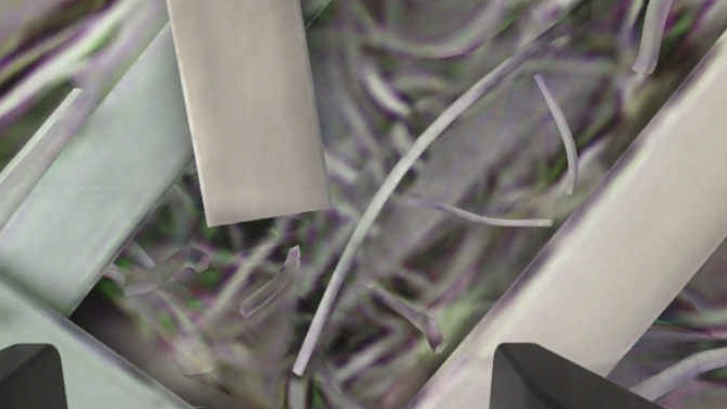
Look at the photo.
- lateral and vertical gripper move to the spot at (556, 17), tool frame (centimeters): right by 5; up by 3
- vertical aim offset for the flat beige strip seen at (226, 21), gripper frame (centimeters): up by 3
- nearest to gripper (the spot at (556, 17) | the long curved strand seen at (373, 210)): long curved strand seen at (373, 210)
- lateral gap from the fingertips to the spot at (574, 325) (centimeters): right by 5
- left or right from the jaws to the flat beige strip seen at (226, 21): left
